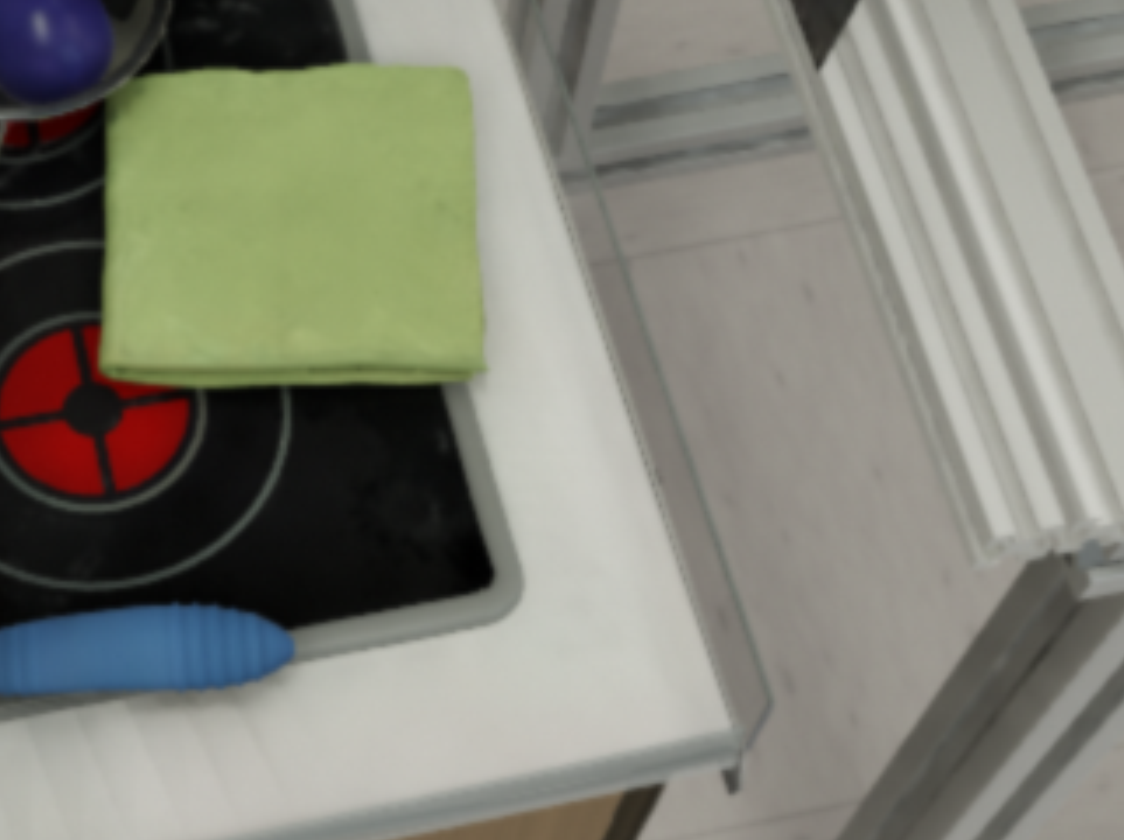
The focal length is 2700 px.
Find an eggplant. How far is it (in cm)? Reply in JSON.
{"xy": [50, 15], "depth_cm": 74.0}
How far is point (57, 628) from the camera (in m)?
0.691
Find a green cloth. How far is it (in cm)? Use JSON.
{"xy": [313, 281], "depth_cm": 74.1}
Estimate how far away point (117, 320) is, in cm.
73.8
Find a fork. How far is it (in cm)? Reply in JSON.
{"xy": [225, 645], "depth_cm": 69.1}
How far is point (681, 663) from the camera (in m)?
0.712
